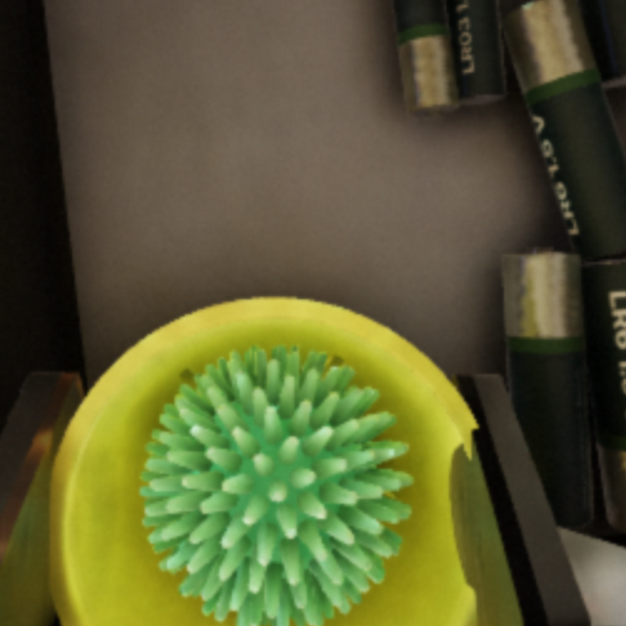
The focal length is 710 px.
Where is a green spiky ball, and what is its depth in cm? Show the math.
Position in the image: (240, 510)
Endpoints: (264, 349), (289, 624)
Apparent size = √((289 − 264)² + (624 − 349)²) = 276 px
True size ≈ 3.6 cm
Depth = focal length × true size ÷ apparent size = 710 × 3.6 ÷ 276 = 9.3 cm
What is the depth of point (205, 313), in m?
0.09
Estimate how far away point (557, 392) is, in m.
0.13
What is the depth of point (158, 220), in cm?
14.4
